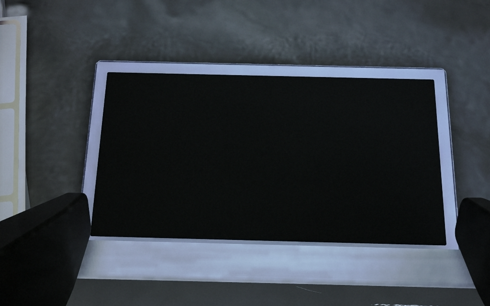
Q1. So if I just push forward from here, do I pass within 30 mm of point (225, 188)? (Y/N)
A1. N

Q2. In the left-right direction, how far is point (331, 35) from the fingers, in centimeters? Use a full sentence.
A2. The left/right displacement of point (331, 35) relative to the tool tip is 4.3 cm right.

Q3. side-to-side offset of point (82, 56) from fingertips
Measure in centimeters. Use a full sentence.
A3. Compared with the fingertips, point (82, 56) sits off to the side by 9.8 cm left.

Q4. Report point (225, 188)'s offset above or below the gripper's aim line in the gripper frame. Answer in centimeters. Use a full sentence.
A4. In the gripper's frame, the vertical correction needed to align with point (225, 188) is 5.3 cm down.

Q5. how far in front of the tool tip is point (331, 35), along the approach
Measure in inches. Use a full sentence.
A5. Point (331, 35) lies ahead of the gripper tips, along the gripper axis, by 7.2 in.

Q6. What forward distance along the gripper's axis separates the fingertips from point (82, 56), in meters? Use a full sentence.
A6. The forward distance from the fingertips along the approach axis to point (82, 56) is 0.175 m.

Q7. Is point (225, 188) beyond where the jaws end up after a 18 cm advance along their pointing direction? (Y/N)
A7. N

